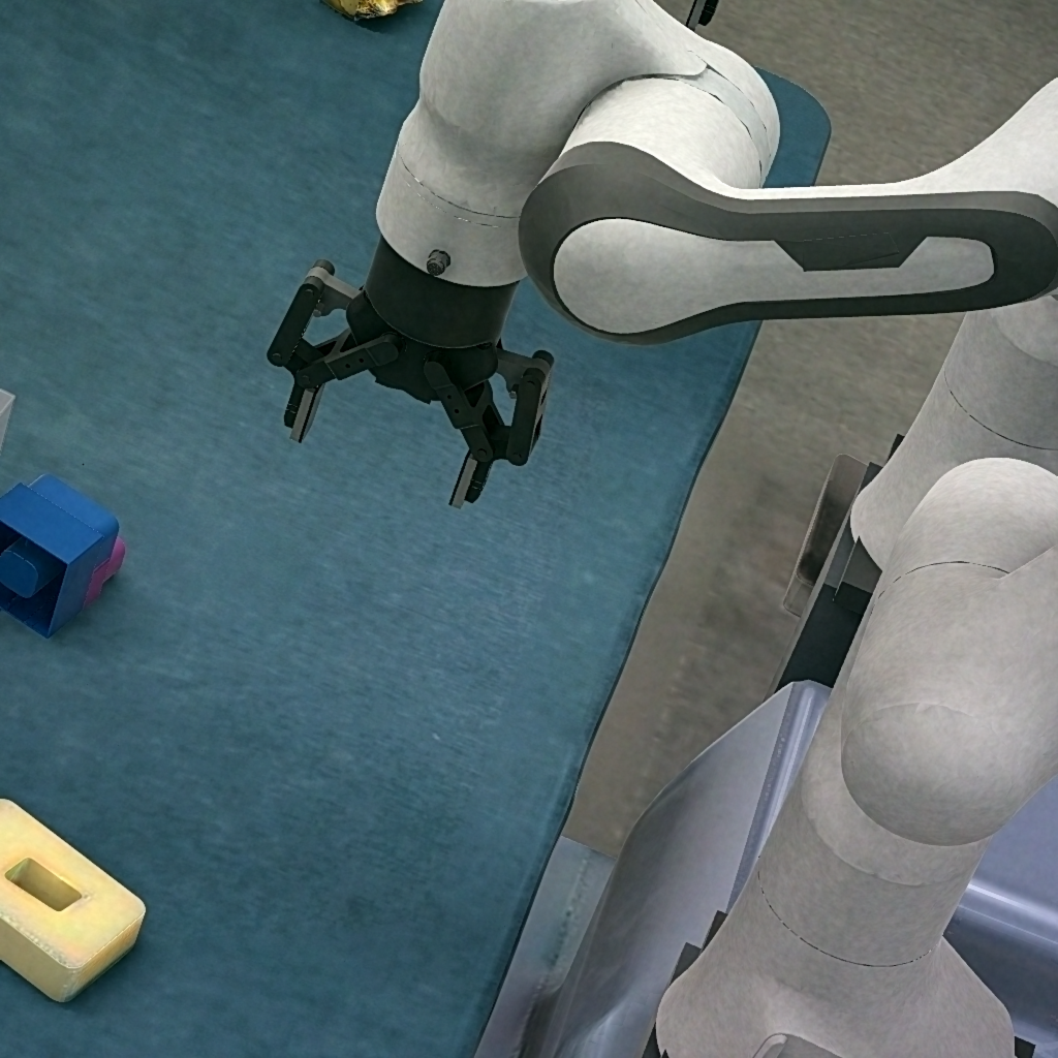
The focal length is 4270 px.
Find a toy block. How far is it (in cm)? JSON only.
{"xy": [39, 573], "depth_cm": 253.1}
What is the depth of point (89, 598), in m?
2.576
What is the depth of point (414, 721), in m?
2.587
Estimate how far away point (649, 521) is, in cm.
278.6
